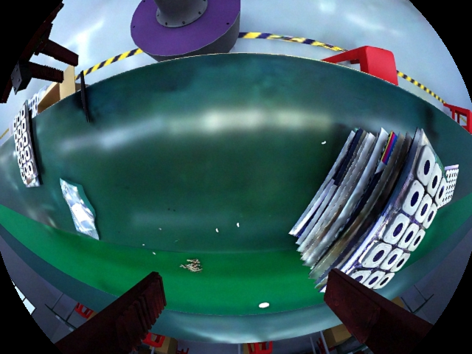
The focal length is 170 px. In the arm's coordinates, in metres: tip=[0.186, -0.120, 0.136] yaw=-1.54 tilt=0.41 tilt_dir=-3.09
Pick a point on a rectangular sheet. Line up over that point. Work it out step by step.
Rectangular sheet: at (405, 207)
Spot straight below the gripper: (238, 177)
Gap right in the image ≈ 0.179 m
Gap up in the image ≈ 0.017 m (measured parallel to the ground, though from here the point appears below the landing spot)
Image right, in the arm's axes = (cos(yaw), sin(yaw)) = (cos(-1.54), sin(-1.54)) = (0.031, -1.000)
Image up, in the arm's axes = (-sin(yaw), cos(yaw)) = (1.000, 0.031)
Move = gap right × image right + gap up × image up = 0.179 × (0.031, -1.000) + 0.017 × (1.000, 0.031) = (0.023, -0.178) m
New position = tip + move = (0.186, -0.120) + (0.023, -0.178) = (0.209, -0.298) m
Length of the move = √(0.023² + (-0.178)²) = 0.179 m
Lined up before moving (within 0.02 m)? 0.179 ≥ 0.02, so no
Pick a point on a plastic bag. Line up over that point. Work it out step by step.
Plastic bag: at (74, 190)
Spot straight below the gripper: (238, 177)
Gap right in the image ≈ -0.352 m
Gap up in the image ≈ -0.023 m
Image right, in the arm's axes = (cos(yaw), sin(yaw)) = (cos(-1.54), sin(-1.54)) = (0.031, -1.000)
Image up, in the arm's axes = (-sin(yaw), cos(yaw)) = (1.000, 0.031)
Move = gap right × image right + gap up × image up = -0.352 × (0.031, -1.000) + (-0.023) × (1.000, 0.031) = (-0.034, 0.351) m
New position = tip + move = (0.186, -0.120) + (-0.034, 0.351) = (0.152, 0.231) m
Length of the move = √((-0.034)² + 0.351²) = 0.353 m
Lined up before moving (within 0.02 m)? 0.353 ≥ 0.02, so no
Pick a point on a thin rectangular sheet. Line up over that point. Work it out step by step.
Thin rectangular sheet: at (348, 205)
Spot straight below the gripper: (238, 177)
Gap right in the image ≈ 0.149 m
Gap up in the image ≈ -0.014 m
Image right, in the arm's axes = (cos(yaw), sin(yaw)) = (cos(-1.54), sin(-1.54)) = (0.031, -1.000)
Image up, in the arm's axes = (-sin(yaw), cos(yaw)) = (1.000, 0.031)
Move = gap right × image right + gap up × image up = 0.149 × (0.031, -1.000) + (-0.014) × (1.000, 0.031) = (-0.009, -0.149) m
New position = tip + move = (0.186, -0.120) + (-0.009, -0.149) = (0.177, -0.269) m
Length of the move = √((-0.009)² + (-0.149)²) = 0.149 m
Lined up before moving (within 0.02 m)? 0.149 ≥ 0.02, so no
